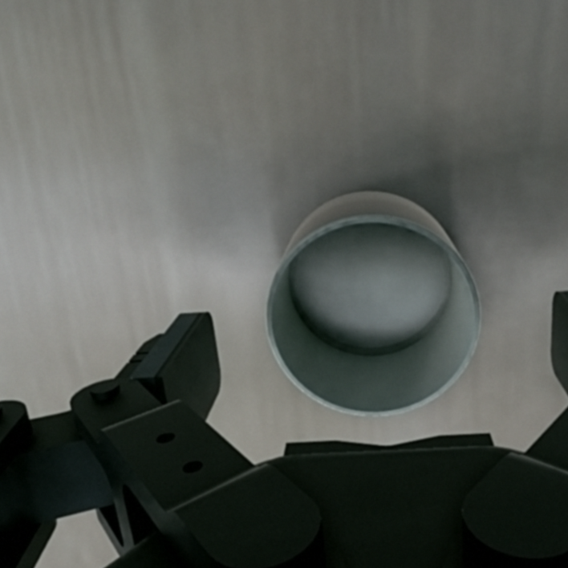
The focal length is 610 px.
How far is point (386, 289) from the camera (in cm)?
20.0
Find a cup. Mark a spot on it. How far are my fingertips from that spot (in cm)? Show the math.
Where the fingertips would meet: at (381, 328), depth: about 15.7 cm
Cup: at (356, 297), depth: about 20.1 cm
Forward = object depth - fingertip depth = 20.1 - 15.7 = 4.4 cm
Right of the fingertips: about -0.6 cm
Down from the fingertips: about -0.7 cm
Straight-line distance = sqrt(forward^2 + right^2 + down^2) = sqrt(4.4^2 + (-0.6)^2 + (-0.7)^2) = 4.5 cm
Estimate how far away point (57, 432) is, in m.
0.106
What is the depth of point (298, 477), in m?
0.083
